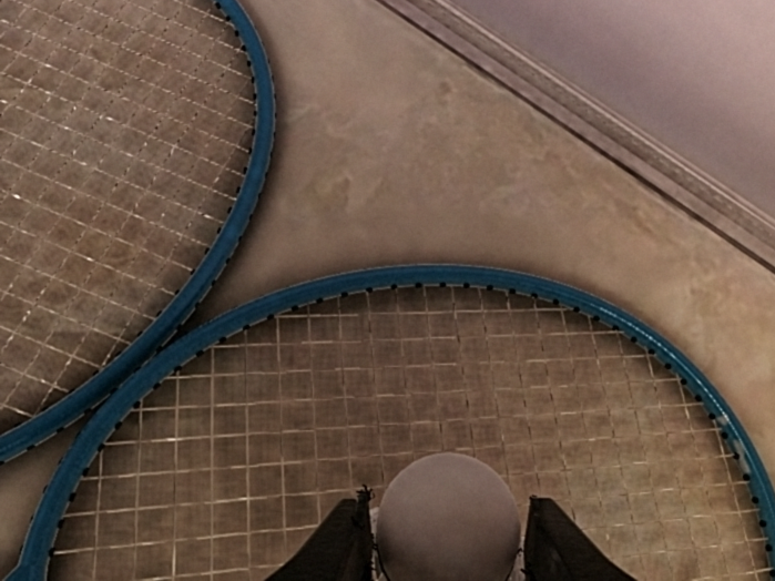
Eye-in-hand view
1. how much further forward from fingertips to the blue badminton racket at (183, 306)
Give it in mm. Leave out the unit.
103
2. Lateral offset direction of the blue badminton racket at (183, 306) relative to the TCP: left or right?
left
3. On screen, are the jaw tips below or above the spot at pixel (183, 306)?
below
